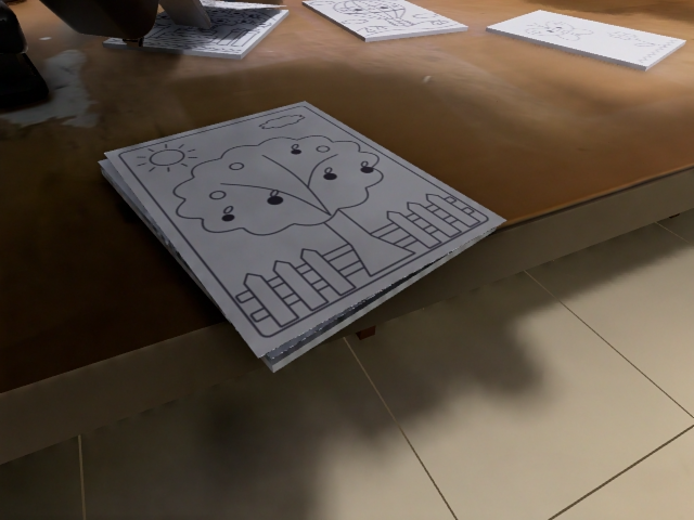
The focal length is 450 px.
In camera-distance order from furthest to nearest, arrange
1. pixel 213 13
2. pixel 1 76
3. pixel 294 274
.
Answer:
1. pixel 213 13
2. pixel 1 76
3. pixel 294 274

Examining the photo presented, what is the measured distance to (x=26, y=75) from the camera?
0.754ft

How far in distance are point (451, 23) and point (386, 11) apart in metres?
0.059

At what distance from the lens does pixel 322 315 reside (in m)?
0.115

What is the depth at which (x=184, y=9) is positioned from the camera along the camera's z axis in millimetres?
268

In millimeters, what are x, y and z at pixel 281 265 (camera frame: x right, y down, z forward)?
(-19, 2, 128)

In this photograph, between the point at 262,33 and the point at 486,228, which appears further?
the point at 262,33

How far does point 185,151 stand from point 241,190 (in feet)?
0.124

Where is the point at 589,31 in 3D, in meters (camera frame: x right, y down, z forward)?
(0.191, -0.180, 0.354)

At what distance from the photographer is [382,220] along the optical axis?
0.481ft

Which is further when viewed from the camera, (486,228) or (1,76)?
(1,76)

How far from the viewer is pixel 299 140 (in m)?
0.187

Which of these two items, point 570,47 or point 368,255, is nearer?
point 368,255

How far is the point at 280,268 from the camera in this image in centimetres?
12.8

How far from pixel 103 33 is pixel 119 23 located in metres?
0.016

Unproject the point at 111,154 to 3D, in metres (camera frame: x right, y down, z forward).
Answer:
(-0.091, -0.041, 0.173)

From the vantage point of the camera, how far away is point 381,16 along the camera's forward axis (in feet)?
1.208

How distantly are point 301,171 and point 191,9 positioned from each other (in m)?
0.170

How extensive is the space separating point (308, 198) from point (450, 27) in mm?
270

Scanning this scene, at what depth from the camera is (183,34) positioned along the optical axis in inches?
12.34

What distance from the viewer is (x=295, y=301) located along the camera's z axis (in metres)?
0.118

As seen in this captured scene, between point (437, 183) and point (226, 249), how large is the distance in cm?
8.0

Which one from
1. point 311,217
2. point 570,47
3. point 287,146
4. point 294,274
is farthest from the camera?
point 570,47
